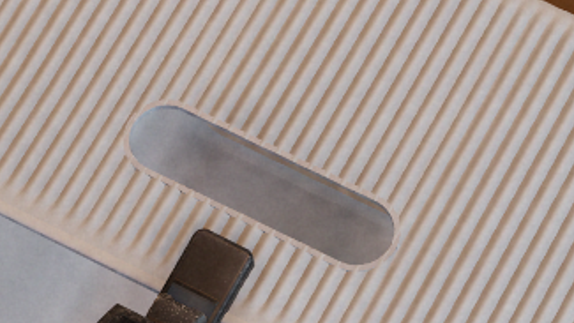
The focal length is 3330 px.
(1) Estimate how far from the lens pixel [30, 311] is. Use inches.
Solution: 56.7 inches
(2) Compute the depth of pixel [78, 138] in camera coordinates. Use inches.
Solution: 44.8 inches
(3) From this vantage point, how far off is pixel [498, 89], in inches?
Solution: 44.8 inches
